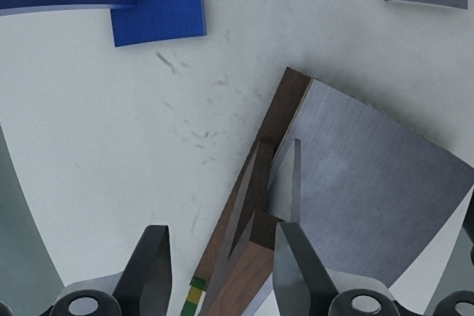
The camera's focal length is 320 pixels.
To line the hand up with the blue stand @ 155,1, how far left or right, and how far up or down?

The move is 58 mm to the left and 134 mm up.

To line the hand up with point 346,132, how far left or right, and how far up or down?

The move is 94 mm to the right and 21 mm up.

How far is it, along the gripper's heading, from the fingertips to the blue stand @ 155,1?

Roughly 204 mm ahead of the tips.

